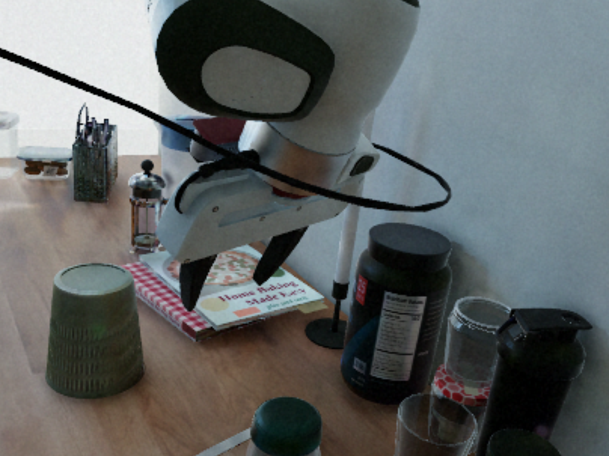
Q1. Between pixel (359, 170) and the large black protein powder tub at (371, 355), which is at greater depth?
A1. the large black protein powder tub at (371, 355)

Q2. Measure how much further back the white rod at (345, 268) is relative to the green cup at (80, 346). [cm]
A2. about 17.8 cm

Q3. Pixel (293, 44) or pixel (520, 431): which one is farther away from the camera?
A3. pixel (520, 431)

